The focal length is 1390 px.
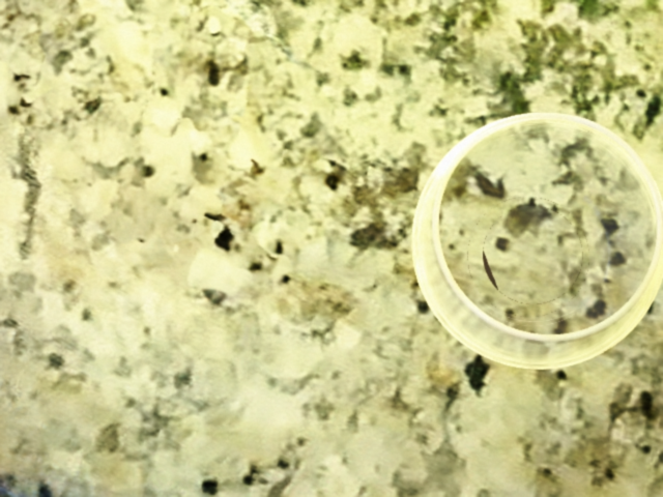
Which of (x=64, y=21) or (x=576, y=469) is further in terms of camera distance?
(x=64, y=21)

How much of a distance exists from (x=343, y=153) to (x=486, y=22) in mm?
71

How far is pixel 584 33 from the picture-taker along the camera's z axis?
0.504 metres

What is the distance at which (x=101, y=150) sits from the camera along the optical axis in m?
0.513

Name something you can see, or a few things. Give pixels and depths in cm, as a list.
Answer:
- small clear glass (582, 224): 49.4 cm

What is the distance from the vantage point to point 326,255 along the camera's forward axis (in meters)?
0.502

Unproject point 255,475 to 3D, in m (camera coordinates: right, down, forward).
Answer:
(-0.027, 0.081, 0.494)

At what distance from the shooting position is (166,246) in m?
0.507

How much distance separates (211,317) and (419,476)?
0.094 meters

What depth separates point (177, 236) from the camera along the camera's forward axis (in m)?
0.507

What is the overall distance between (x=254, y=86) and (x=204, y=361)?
0.103 meters

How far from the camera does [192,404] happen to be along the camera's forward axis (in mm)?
499

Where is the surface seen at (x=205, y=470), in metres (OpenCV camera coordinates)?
(-0.045, 0.079, 0.496)

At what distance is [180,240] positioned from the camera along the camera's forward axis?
1.662 ft

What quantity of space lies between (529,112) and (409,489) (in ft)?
0.466

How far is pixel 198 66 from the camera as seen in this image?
514 millimetres
